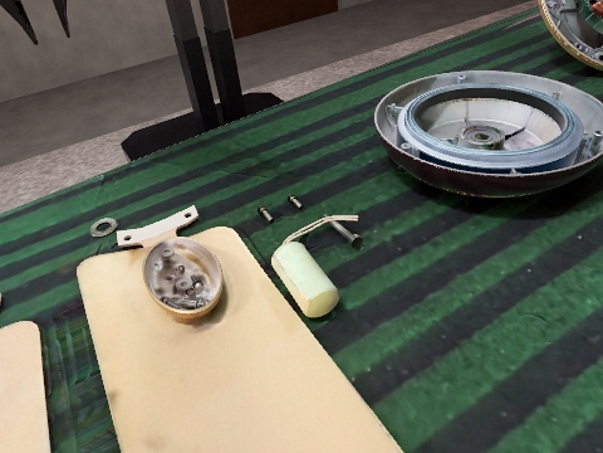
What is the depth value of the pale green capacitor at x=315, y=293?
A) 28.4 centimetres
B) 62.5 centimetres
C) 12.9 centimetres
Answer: A) 28.4 centimetres
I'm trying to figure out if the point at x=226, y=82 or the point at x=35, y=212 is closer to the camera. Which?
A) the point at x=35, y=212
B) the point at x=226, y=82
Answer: A) the point at x=35, y=212
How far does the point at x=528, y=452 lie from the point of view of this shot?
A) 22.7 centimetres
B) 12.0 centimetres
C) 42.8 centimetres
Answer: A) 22.7 centimetres
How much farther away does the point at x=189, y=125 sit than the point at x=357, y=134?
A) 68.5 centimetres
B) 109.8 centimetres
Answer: B) 109.8 centimetres
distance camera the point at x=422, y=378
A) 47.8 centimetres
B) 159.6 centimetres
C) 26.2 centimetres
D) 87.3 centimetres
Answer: C) 26.2 centimetres
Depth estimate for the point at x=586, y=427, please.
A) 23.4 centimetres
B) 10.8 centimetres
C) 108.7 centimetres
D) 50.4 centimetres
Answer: A) 23.4 centimetres
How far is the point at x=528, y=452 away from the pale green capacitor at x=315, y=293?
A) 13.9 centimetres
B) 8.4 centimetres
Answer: A) 13.9 centimetres
